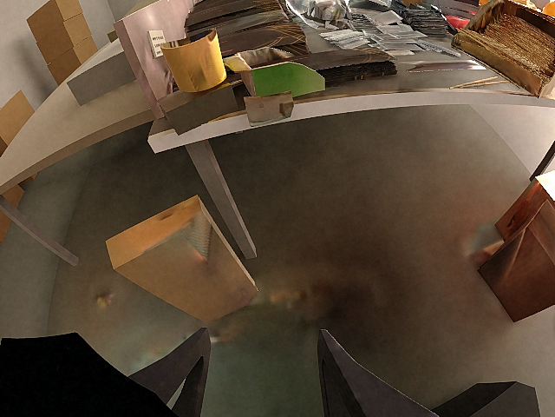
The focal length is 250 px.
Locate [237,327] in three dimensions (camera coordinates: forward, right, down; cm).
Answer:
(78.5, -13.7, 40.4)

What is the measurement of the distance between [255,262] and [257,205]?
263mm

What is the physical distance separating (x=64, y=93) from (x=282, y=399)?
1556 mm

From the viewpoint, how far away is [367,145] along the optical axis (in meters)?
1.20

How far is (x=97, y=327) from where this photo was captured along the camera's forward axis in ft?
2.66

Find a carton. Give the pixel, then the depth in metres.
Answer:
(205, 271), 0.558 metres

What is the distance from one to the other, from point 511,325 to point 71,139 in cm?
153.0

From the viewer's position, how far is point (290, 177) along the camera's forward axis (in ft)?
3.74

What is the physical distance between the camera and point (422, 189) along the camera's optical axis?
1.00 meters

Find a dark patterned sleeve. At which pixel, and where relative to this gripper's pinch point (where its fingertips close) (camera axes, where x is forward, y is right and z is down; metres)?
(255, 3), offset (0.462, -0.058, -0.670)

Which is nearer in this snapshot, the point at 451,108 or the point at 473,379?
the point at 473,379

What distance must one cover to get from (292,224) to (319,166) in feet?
1.10

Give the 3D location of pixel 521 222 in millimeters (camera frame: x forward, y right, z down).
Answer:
(673, 975, 57)

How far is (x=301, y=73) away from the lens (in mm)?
350

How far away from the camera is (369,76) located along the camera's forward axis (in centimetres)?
39.5

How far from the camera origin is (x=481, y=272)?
2.384 ft

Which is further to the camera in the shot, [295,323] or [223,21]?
[295,323]

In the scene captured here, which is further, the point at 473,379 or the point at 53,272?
the point at 53,272

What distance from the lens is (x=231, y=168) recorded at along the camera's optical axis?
1227 millimetres
